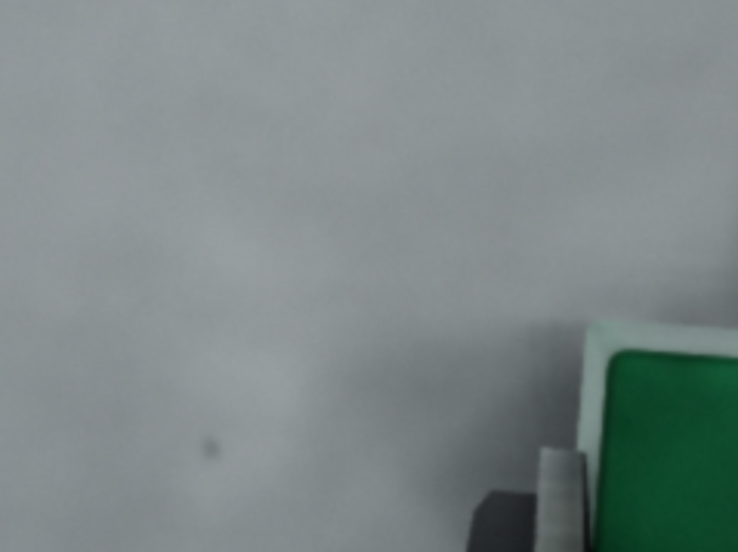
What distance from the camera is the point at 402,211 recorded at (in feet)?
0.628

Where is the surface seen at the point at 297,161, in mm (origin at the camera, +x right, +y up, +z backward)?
(-9, 15, -193)

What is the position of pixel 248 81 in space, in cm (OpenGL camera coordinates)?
(-1.6, 2.6, -19.3)

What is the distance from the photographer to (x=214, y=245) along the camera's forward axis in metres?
0.195

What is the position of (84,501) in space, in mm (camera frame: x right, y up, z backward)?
(-39, -31, -198)

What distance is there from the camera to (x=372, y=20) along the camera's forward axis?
7.53 inches

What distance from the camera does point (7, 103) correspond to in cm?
19.7

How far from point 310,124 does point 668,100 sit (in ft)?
0.156

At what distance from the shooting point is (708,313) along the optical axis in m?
0.187

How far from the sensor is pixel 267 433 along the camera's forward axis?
0.638 ft

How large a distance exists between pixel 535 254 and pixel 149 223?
5.2 cm

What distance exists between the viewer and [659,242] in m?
0.187

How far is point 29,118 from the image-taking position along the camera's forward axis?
197mm

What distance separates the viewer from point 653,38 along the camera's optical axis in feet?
0.613
